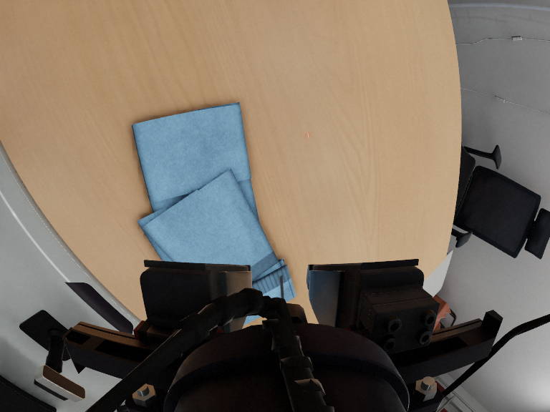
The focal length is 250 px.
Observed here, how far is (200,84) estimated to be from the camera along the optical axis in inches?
9.42

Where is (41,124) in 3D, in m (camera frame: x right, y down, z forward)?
(-0.245, -0.086, 0.173)

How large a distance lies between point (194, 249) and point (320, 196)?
0.20m

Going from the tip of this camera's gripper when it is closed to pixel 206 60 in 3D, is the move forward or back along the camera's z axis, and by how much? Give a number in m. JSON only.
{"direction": "forward", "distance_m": 0.074}

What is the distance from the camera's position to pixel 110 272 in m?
0.27

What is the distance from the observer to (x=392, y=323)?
0.06 m

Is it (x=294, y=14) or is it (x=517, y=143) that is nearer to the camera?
(x=294, y=14)

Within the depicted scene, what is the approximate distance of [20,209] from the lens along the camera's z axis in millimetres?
190

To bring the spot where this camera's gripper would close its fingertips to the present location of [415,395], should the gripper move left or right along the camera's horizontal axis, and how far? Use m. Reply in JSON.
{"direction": "right", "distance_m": 0.035}

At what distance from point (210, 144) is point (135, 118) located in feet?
0.29

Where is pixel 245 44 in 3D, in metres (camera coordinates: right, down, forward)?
(-0.032, -0.180, 0.240)

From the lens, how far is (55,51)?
15.0cm

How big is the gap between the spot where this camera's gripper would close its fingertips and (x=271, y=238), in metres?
0.21

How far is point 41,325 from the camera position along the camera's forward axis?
238mm

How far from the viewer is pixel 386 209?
46.3cm

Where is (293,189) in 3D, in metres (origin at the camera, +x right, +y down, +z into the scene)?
(0.026, -0.022, 0.347)

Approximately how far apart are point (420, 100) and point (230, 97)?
14.22 inches

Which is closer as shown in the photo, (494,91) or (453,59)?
(453,59)

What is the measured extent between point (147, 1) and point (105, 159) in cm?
17.5

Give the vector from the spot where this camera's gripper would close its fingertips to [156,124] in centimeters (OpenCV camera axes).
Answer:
(-12.4, -12.6, 7.2)

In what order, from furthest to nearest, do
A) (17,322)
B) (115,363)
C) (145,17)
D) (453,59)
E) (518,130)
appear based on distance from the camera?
(518,130)
(453,59)
(17,322)
(145,17)
(115,363)

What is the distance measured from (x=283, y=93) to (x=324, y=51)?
0.276 feet

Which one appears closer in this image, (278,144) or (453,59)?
(278,144)

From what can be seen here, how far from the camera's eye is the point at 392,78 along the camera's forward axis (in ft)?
1.13

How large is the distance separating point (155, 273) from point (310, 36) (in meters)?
0.31

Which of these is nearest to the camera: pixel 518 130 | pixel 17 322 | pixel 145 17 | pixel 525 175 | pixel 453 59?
pixel 145 17

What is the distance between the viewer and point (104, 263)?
10.38 inches
